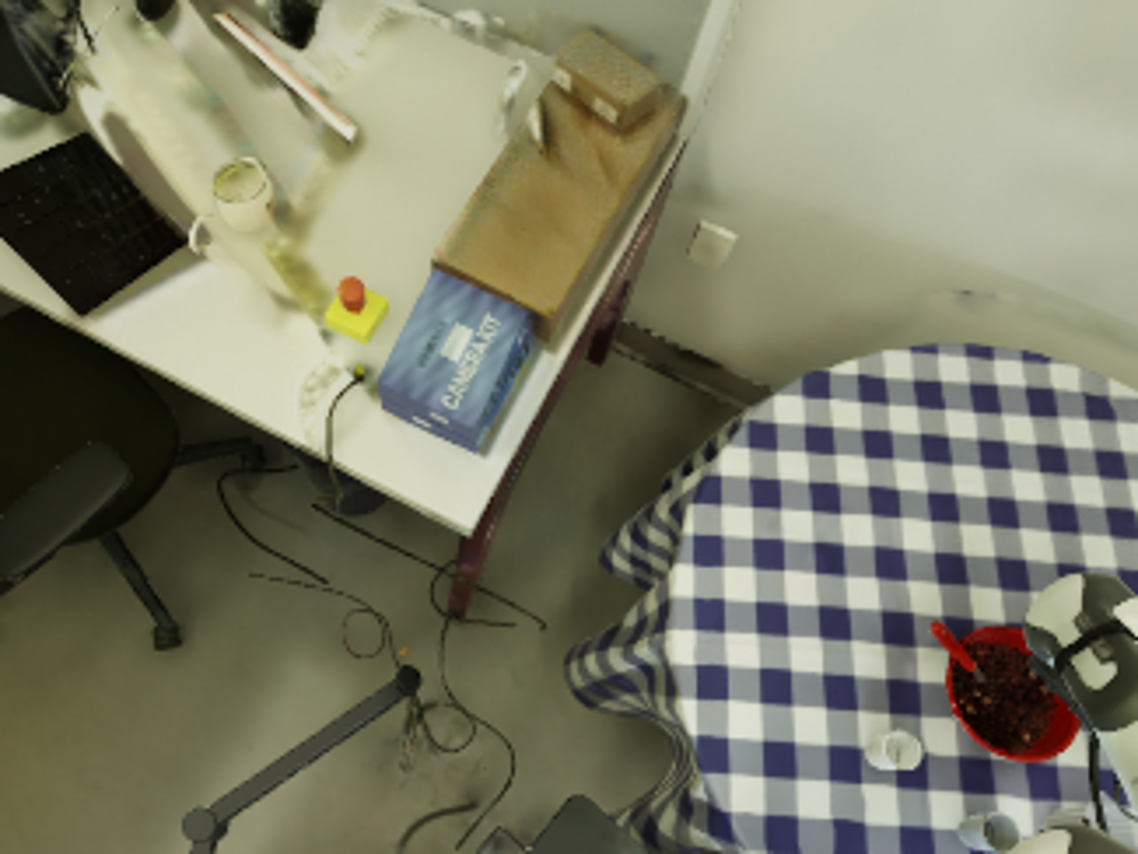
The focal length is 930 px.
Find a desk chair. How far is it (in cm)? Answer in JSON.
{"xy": [64, 407], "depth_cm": 163.1}
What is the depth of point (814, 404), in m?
1.33
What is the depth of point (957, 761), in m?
1.16
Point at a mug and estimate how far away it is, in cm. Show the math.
Location: (250, 190)
Opposite edges: (241, 158), (241, 230)
Size in pixels = 230 − 158 = 72 px
True size ≈ 10.4 cm
Distance = focal length × true size / size in pixels = 930 × 10.4 / 72 = 134.3 cm
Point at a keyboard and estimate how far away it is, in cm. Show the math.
Location: (29, 201)
Opposite edges: (28, 262), (122, 168)
Size in pixels = √((122 − 28)² + (262 − 168)²) = 133 px
True size ≈ 20.2 cm
Distance = focal length × true size / size in pixels = 930 × 20.2 / 133 = 141.2 cm
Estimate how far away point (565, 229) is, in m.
1.34
